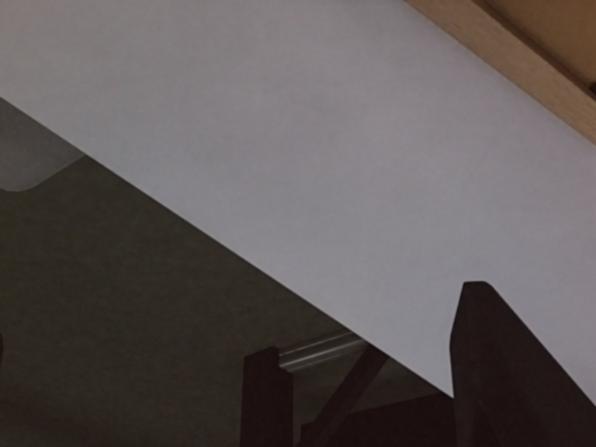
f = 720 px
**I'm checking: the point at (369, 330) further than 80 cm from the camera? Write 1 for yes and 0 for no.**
0

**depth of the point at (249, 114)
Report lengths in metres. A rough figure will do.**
That's 0.21 m.

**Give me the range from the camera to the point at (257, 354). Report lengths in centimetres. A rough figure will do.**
It's about 160 cm away.

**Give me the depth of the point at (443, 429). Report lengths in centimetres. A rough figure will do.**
150 cm or so.

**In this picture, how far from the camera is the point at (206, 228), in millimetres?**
The point at (206, 228) sits about 258 mm away.

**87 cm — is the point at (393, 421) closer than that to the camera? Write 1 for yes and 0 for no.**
0

